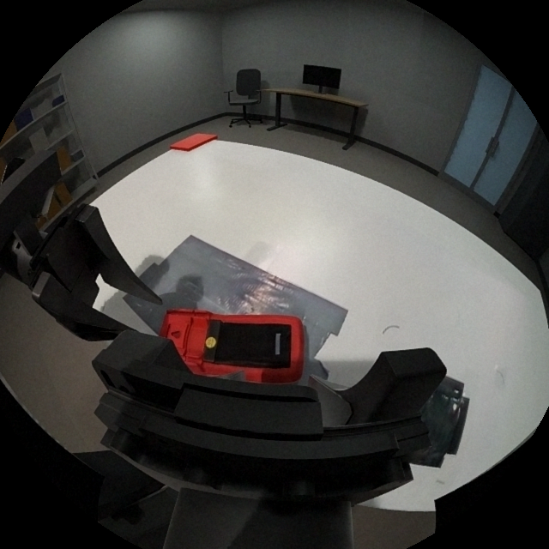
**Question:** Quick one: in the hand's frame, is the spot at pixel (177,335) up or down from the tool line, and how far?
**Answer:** Shift 1.5 centimetres down.

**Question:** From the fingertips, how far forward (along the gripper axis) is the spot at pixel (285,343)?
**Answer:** Still 5.9 centimetres.

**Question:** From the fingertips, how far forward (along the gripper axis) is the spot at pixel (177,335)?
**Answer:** Still 5.5 centimetres.

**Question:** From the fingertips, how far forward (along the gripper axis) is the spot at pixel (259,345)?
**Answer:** Still 5.8 centimetres.

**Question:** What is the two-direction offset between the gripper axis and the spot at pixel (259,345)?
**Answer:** Go 2.1 centimetres left and 1.9 centimetres down.

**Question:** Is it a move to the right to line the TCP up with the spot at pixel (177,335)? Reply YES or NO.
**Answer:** NO

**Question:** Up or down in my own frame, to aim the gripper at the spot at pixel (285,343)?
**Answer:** Go down.

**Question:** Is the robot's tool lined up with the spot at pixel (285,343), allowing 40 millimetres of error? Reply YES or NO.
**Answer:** YES

